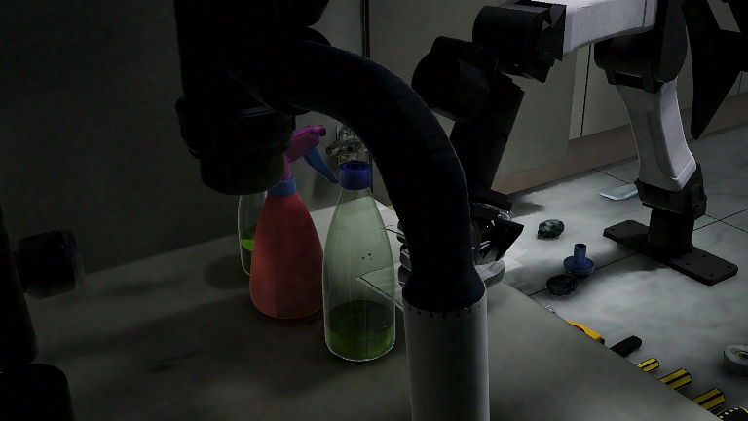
**Before the grasp: does the clear bottle @ (362, 304) fit within a 3 cm grip aperture?
[1] No [2] Yes**
1

**Camera-to-pink spray bottle @ (280, 273) range?
[1] 48.7 cm [2] 213.4 cm [3] 79.7 cm [4] 130.4 cm**
3

**Is the clear bottle @ (362, 304) or the blue flanged disc @ (575, 267) the nearer one?
[1] the clear bottle [2] the blue flanged disc**
1

